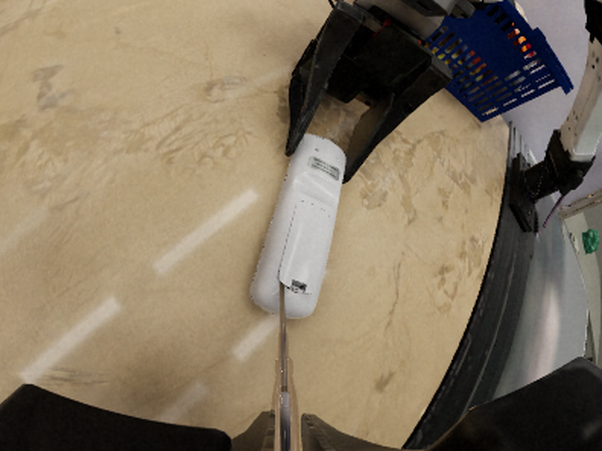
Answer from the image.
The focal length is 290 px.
Of the white battery cover located at (x=309, y=217) and the blue plastic basket located at (x=499, y=61), which one is farther from the camera? Answer in a sentence.
The blue plastic basket is further.
is the white remote control located at (x=313, y=182) behind the surface at (x=392, y=217) depth-wise
No.
How far does the camera sit from the surface at (x=53, y=52) in inches? Tell me briefly.
Close to 6.0 inches.
dist the surface at (x=386, y=41) to the surface at (x=392, y=217) in inches? Tell me briefly.
Best guess: 6.1 inches.
Determine whether the surface at (x=164, y=131) is located at a distance greater than 3 inches from the camera.
Yes.
Work out how far the blue plastic basket located at (x=499, y=61) is from the white remote control located at (x=313, y=182). Report lengths in inches. Answer in a sentence.
The distance is about 16.1 inches.
Would the surface at (x=386, y=41) be farther from the viewpoint than the surface at (x=494, y=307)?
No.
is the surface at (x=479, y=85) closer than 7 inches to the camera
No.
